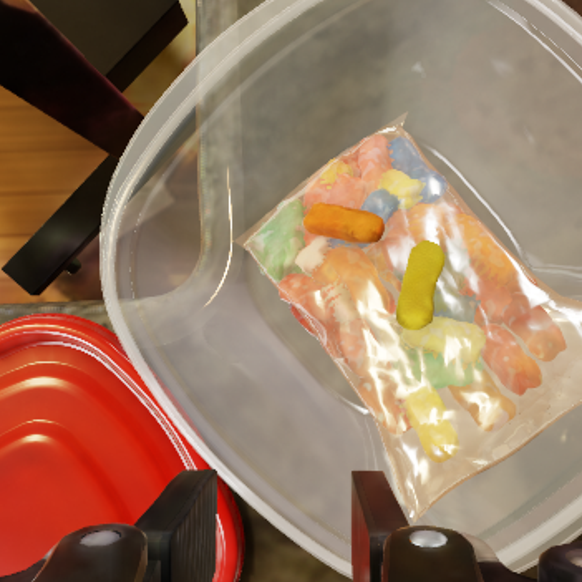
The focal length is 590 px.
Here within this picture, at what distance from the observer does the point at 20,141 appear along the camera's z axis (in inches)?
46.73

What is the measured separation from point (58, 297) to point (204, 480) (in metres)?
1.162

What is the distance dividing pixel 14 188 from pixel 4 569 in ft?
3.538

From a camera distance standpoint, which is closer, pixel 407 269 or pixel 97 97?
pixel 407 269

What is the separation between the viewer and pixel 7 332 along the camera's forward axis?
24.5 centimetres

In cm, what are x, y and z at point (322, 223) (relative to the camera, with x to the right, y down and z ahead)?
(1.1, -2.4, 21.0)

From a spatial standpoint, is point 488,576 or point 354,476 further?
point 354,476

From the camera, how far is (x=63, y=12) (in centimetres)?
98.7

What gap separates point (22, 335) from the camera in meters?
0.246

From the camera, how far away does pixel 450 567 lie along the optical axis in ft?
0.223

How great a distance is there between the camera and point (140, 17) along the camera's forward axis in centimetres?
98.4

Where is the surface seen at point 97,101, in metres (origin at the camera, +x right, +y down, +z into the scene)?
(-0.238, -0.232, 0.744)

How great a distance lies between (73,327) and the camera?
24.4cm

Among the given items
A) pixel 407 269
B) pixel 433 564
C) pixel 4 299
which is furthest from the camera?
pixel 4 299

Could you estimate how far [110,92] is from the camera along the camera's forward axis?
751 mm

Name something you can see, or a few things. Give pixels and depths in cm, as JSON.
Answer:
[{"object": "small yellow cylinder", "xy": [412, 294], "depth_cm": 19.5}, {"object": "small orange stick", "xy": [319, 221], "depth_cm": 21.2}]

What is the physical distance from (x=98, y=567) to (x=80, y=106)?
2.417 ft

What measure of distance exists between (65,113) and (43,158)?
20.80 inches
